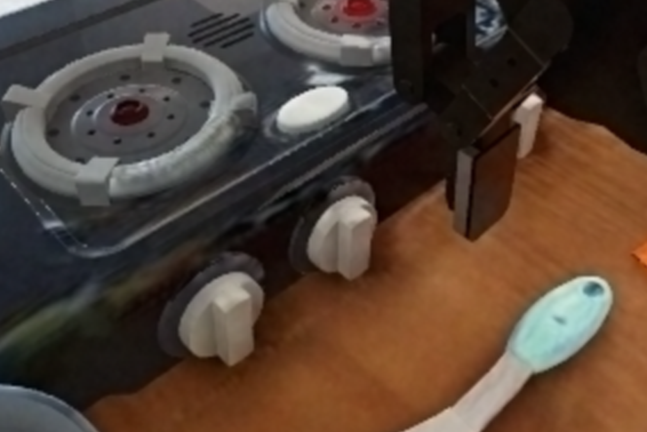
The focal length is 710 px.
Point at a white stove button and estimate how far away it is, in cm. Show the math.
Position in the image: (312, 104)
Endpoints: (276, 121), (347, 98)
Span in pixels = √((347 - 276)² + (121 - 98)²) = 75 px
Real span ≈ 2.8 cm
Depth = focal length · real span / span in pixels = 710 · 2.8 / 75 = 26.5 cm
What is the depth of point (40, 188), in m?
0.23
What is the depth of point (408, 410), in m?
0.21
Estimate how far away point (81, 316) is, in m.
0.19
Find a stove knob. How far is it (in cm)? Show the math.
Position in the image: (334, 234)
Endpoints: (313, 230), (369, 241)
Span in pixels = √((369 - 313)² + (241 - 230)²) = 57 px
Real span ≈ 2.0 cm
Depth = focal length · real span / span in pixels = 710 · 2.0 / 57 = 24.9 cm
